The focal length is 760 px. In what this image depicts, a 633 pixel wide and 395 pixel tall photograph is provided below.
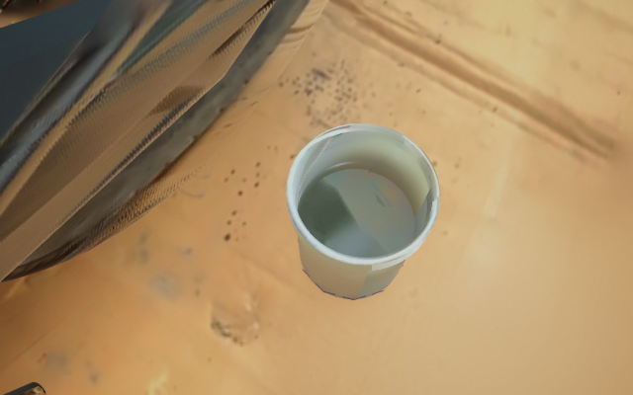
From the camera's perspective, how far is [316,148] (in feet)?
2.039

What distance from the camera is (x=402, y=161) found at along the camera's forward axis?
0.643 meters

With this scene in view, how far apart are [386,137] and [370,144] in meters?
0.021

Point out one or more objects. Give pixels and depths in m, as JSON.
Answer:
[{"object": "white bucket", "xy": [353, 190], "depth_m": 0.678}]

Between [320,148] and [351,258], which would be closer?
[351,258]

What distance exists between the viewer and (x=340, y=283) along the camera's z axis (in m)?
0.665

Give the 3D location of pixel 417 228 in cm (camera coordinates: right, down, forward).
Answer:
(8.7, 2.7, 65.4)

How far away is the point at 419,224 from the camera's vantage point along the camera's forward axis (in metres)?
0.647

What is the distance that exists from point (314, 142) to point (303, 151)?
12 mm

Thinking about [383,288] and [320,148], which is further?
[383,288]

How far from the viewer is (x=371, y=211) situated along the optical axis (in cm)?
67.0

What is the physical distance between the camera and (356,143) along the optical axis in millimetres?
643

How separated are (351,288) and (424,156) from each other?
141mm

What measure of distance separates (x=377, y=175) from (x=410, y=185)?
39 mm

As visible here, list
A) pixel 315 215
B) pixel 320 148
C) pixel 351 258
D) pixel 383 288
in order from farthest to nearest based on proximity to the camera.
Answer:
pixel 383 288 > pixel 315 215 > pixel 320 148 > pixel 351 258

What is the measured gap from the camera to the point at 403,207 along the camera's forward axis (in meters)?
0.673

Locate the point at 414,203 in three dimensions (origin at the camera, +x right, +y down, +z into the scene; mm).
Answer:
(86, 6, 664)

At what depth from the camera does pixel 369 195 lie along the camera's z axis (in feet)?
2.219
